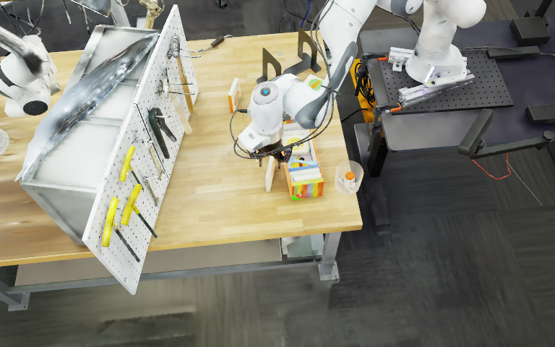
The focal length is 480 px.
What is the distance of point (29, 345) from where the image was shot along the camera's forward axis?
2086mm

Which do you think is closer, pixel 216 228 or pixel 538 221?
pixel 216 228

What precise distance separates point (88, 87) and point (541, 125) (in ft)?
5.077

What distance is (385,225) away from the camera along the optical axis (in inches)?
90.46

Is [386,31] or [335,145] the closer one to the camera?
[335,145]

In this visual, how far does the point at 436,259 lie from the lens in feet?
7.426

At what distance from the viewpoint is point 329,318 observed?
2129 mm

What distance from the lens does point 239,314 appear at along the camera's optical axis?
7.027 feet

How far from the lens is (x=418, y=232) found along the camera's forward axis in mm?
2338

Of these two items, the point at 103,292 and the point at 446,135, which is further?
the point at 103,292

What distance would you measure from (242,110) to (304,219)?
0.409m

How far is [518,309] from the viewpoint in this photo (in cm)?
213.8

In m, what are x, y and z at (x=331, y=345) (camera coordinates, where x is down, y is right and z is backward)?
(0.741, 0.232, -2.069)

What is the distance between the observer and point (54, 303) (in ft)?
7.152

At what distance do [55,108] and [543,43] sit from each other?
6.024 ft

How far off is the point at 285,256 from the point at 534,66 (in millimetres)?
1333

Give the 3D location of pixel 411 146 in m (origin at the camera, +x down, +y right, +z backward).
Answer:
(-0.097, 0.478, -1.711)
